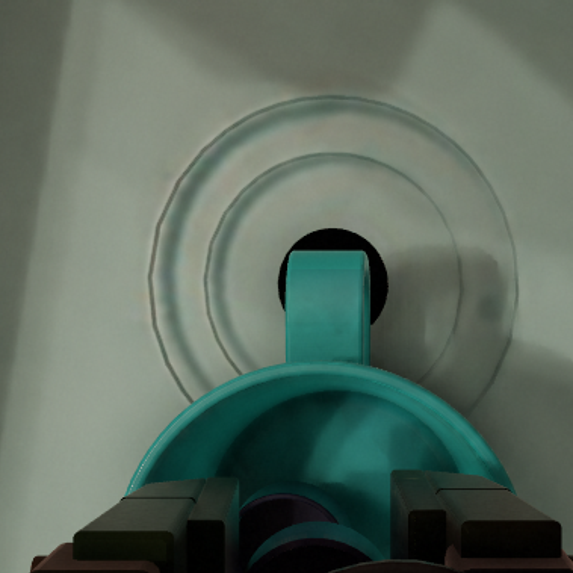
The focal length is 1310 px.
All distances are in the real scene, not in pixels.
[INFO] est. distance the point at <251, 117> to the point at <133, 498>: 0.098m
[INFO] the point at <286, 216> camera depth: 0.241m
[INFO] range the point at <554, 294> to the point at <17, 401>: 0.100m
[INFO] depth difference (the point at <554, 294> farther than the point at <133, 498>): 0.073m
